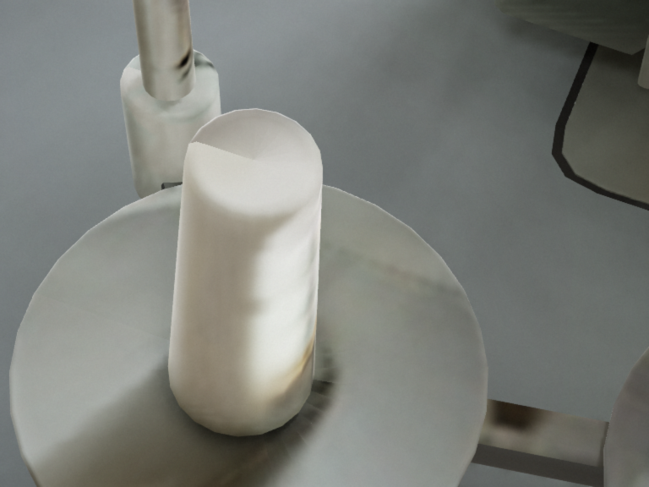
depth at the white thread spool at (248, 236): 38 centimetres
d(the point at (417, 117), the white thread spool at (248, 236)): 27 centimetres
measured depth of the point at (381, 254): 49 centimetres
